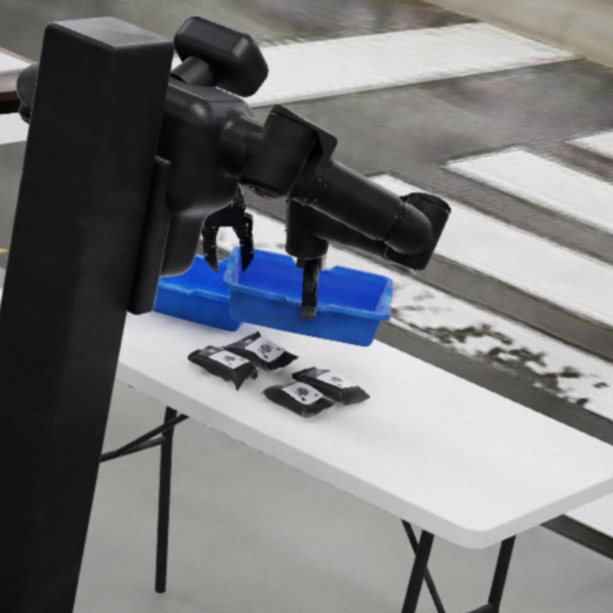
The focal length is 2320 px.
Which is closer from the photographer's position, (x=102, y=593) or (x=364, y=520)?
(x=102, y=593)

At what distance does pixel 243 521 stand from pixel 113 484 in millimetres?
335

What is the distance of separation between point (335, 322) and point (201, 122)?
27.78 inches

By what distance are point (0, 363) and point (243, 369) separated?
26.07 inches

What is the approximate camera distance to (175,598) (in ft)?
16.941

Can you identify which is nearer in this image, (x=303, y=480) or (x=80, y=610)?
(x=80, y=610)

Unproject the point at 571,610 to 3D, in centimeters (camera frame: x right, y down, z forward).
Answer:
(62.9, 72.1, 550.4)

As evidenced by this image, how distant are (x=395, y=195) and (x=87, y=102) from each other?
551 millimetres

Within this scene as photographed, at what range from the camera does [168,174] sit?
148.72 inches

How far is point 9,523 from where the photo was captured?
12.737ft

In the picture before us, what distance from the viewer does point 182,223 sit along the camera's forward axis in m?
3.866

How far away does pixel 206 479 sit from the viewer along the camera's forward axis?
19.008 feet

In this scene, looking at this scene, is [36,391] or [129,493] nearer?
[36,391]

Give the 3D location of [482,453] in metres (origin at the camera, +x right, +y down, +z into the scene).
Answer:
(0.325, 0.273, 4.291)

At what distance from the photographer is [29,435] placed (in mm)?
3821

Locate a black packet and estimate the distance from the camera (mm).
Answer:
(305, 406), 4272 mm

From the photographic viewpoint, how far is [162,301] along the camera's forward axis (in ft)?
15.209

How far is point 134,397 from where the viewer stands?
20.340 feet
